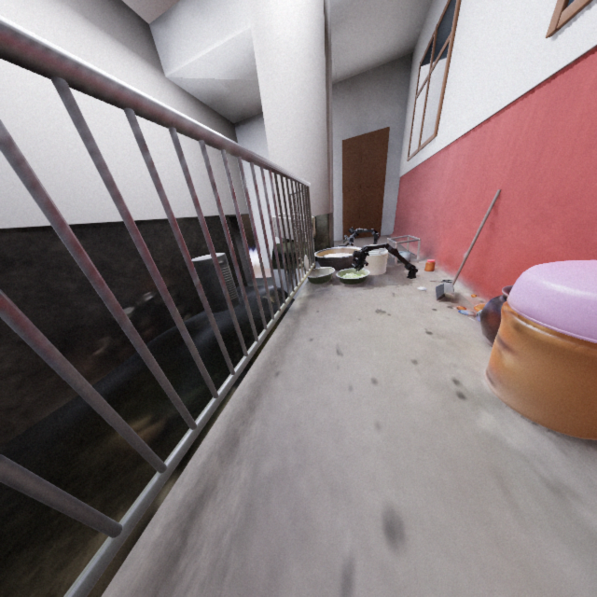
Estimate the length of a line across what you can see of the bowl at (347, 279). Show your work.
Physical size ~ 33.5 cm
Edge pixels: (337, 276), (367, 276)
Size in pixels = 367 - 337 = 30 px
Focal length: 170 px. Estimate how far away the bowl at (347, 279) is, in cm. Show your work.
Distance from the camera = focal length * physical size / size in pixels = 170 * 33.5 / 30 = 189.8 cm
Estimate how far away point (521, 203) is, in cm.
96.1
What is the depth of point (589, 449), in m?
0.50
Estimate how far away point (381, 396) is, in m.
0.72
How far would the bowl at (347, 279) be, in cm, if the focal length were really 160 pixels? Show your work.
Distance from the camera = focal length * physical size / size in pixels = 160 * 33.5 / 30 = 178.7 cm
